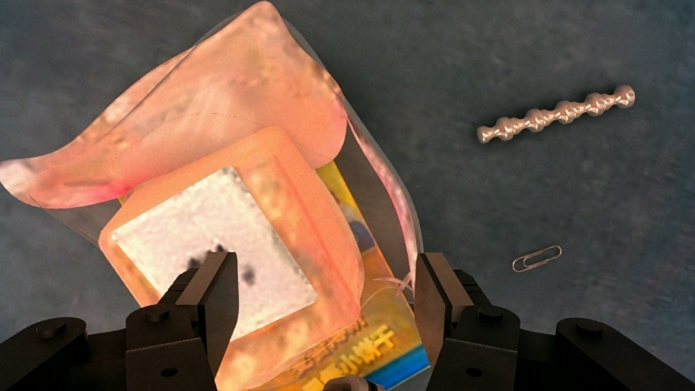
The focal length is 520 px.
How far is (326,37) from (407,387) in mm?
187

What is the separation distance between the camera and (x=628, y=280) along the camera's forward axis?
0.287m

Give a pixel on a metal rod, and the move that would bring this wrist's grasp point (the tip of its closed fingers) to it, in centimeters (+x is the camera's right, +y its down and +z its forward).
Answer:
(514, 124), offset (8.8, -6.2, 10.6)

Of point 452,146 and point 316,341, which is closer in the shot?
point 316,341

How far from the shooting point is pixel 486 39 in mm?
259

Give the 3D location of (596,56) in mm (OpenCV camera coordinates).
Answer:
(127, -71, 266)

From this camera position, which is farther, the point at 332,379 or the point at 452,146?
the point at 452,146

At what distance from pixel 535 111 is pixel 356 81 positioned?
0.090m

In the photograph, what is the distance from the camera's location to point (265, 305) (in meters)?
0.188

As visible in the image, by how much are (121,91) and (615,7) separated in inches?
9.68

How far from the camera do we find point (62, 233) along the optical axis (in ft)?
0.828

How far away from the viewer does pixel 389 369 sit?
0.242 meters

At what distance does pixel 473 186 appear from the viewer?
0.885 feet

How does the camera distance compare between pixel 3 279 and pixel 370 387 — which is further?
pixel 3 279

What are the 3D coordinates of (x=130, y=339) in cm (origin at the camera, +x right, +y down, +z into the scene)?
(-4.1, 2.7, 9.8)

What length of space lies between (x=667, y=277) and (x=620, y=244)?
0.036m

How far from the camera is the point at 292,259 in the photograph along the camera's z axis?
0.186 metres

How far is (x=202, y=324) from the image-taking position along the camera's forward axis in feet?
0.381
